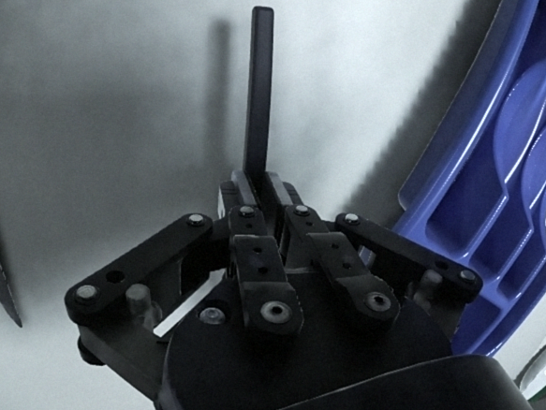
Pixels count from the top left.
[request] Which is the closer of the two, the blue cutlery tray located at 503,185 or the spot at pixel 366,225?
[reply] The spot at pixel 366,225, I think.
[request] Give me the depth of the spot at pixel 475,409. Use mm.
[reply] The spot at pixel 475,409 sits about 35 mm away.
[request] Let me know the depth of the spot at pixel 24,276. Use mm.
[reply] The camera is 198 mm from the spot at pixel 24,276.
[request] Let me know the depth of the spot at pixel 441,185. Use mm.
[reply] The camera is 182 mm from the spot at pixel 441,185.
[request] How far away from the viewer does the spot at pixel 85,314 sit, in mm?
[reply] Its depth is about 70 mm.
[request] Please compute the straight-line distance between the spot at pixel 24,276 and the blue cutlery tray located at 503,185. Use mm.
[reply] About 346 mm.
